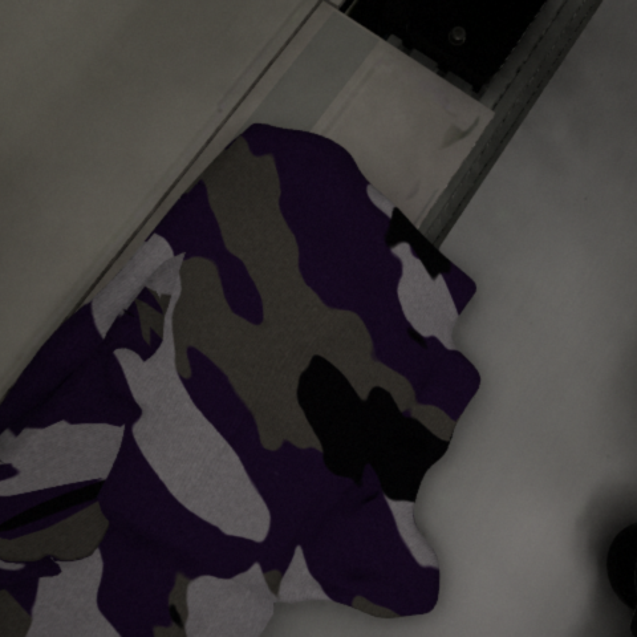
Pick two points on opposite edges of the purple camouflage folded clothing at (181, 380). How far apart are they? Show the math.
Physical span ≈ 24.6 cm
Edge pixels: (17, 380), (480, 380)
Span in pixels = 480 - 17 = 463 px
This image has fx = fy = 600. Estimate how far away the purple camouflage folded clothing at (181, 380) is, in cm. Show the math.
Distance = focal length · physical span / span in pixels = 600 · 24.6 / 463 = 31.9 cm
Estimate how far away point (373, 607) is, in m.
0.340
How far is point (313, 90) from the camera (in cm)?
39.9
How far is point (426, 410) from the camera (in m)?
0.354
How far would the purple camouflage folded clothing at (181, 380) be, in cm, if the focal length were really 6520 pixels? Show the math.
Distance = focal length · physical span / span in pixels = 6520 · 24.6 / 463 = 346.4 cm
